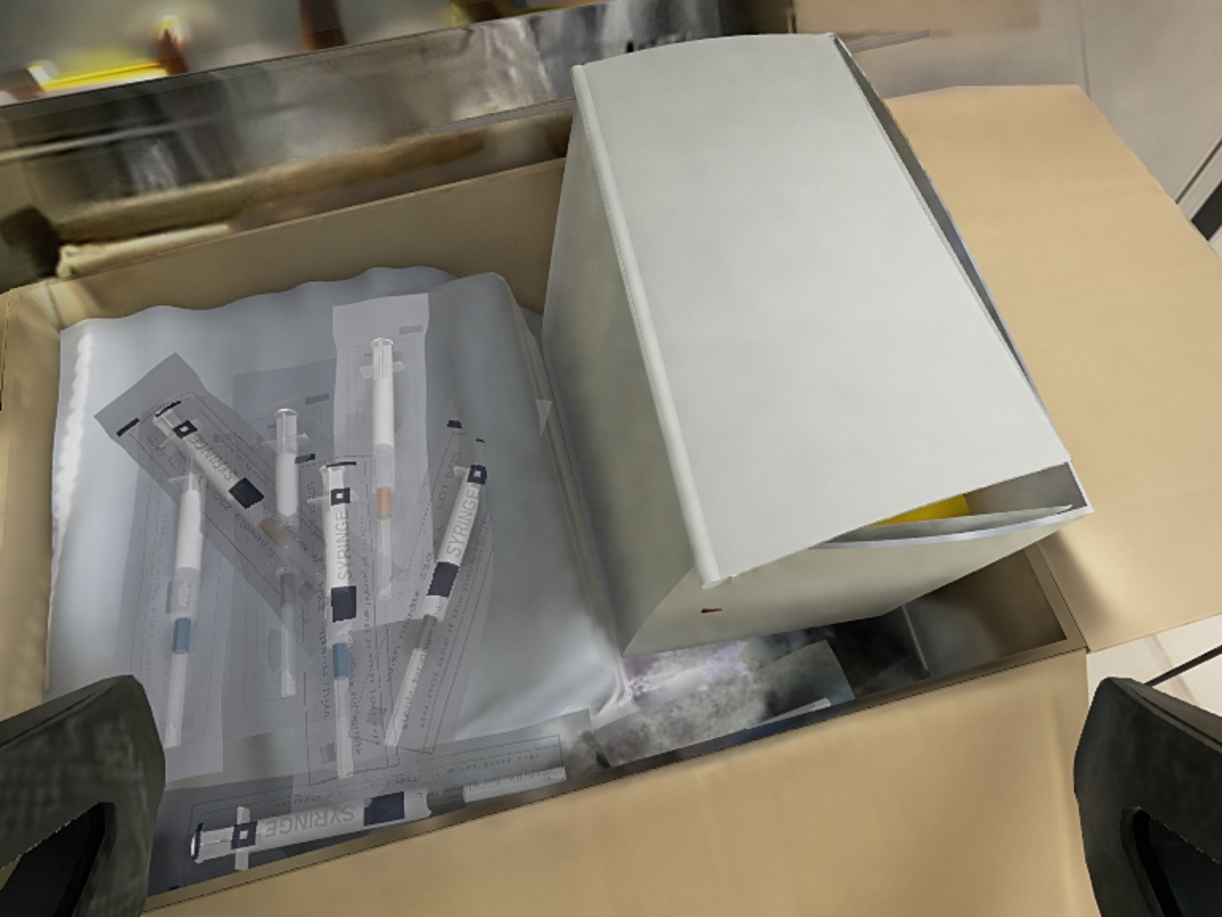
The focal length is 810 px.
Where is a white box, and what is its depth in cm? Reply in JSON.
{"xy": [777, 322], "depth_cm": 24.9}
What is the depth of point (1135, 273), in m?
0.35
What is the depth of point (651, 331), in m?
0.25
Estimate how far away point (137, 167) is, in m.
0.36
